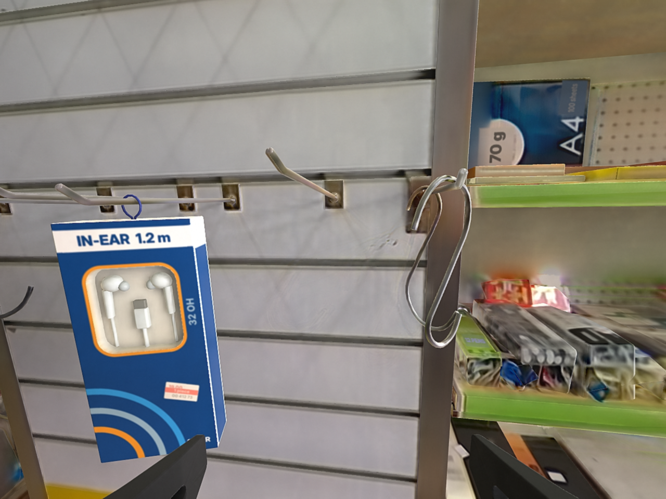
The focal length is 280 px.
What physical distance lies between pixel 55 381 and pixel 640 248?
1.169 metres

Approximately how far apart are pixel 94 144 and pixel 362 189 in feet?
1.147

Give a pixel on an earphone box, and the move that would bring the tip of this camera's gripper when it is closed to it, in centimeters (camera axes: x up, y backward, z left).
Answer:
(127, 291), offset (4.5, -9.2, 14.8)

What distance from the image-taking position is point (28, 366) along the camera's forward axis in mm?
444

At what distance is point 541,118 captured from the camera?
0.572 m

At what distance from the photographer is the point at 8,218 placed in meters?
0.398

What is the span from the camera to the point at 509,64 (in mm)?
588

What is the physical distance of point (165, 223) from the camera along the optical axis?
0.192 m

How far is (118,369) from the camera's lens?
0.675ft

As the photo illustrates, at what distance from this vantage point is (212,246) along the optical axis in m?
0.361

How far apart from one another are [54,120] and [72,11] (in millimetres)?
129

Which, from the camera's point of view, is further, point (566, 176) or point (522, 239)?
point (522, 239)

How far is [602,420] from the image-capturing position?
1.140 feet

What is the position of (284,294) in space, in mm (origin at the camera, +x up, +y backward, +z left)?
(-58, -359, 62)

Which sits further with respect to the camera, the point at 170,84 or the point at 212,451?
the point at 212,451

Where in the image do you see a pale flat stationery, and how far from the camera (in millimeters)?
(482, 180), 337 millimeters

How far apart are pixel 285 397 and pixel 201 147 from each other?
1.145 ft

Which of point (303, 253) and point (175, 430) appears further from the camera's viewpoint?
point (303, 253)

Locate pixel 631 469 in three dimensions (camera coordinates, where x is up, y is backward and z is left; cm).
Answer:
(-42.0, -53.1, -57.1)
